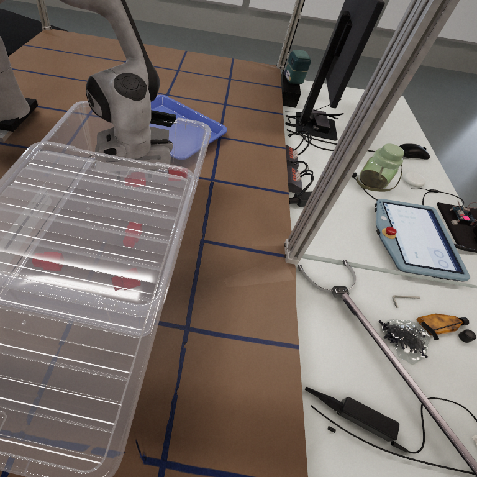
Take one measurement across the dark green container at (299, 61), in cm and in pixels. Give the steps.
Physical size ≈ 15.2 cm
Endpoints: (292, 83), (303, 50)
Apparent size = √((303 − 292)² + (83 − 50)²) = 35 px
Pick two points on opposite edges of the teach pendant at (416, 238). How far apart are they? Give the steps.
Physical size ≈ 28.6 cm
Endpoints: (377, 232), (466, 247)
Apparent size = √((466 − 377)² + (247 − 232)²) = 90 px
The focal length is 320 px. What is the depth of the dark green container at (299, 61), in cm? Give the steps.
Depth = focal length × physical size ÷ apparent size = 320 × 15.2 ÷ 35 = 139.0 cm
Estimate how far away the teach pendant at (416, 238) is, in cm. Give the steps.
Depth = focal length × physical size ÷ apparent size = 320 × 28.6 ÷ 90 = 101.7 cm
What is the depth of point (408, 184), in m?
1.195
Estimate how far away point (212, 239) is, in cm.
83.4
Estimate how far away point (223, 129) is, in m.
1.117
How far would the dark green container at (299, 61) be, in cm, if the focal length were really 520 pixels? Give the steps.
Depth = focal length × physical size ÷ apparent size = 520 × 15.2 ÷ 35 = 225.8 cm
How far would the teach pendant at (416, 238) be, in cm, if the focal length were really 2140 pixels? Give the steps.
Depth = focal length × physical size ÷ apparent size = 2140 × 28.6 ÷ 90 = 680.0 cm
